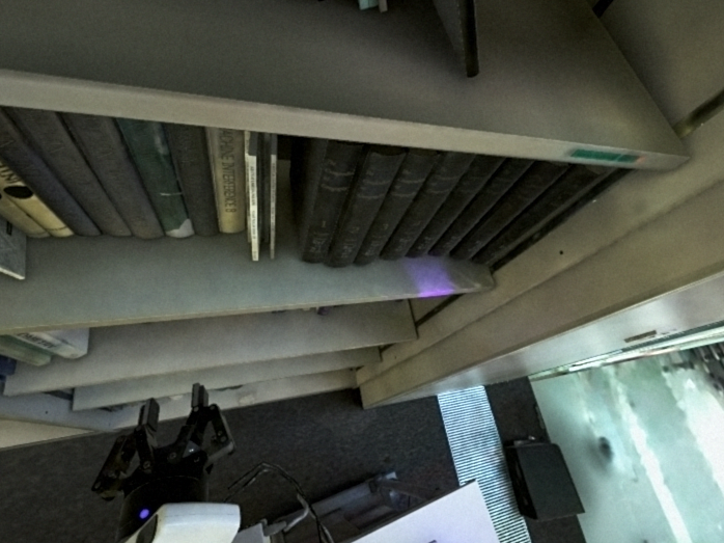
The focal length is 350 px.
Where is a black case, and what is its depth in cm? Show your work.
Pixel: (547, 492)
Edge pixels: (512, 486), (569, 471)
Apparent span = √((569 − 512)² + (486 − 471)²) = 59 px
True span ≈ 29.5 cm
Depth = focal length × true span ÷ apparent span = 350 × 29.5 ÷ 59 = 175.0 cm
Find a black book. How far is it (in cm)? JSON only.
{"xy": [313, 198], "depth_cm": 48.0}
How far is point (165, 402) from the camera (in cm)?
140.9
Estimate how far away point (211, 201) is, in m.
0.516
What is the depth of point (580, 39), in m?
0.447
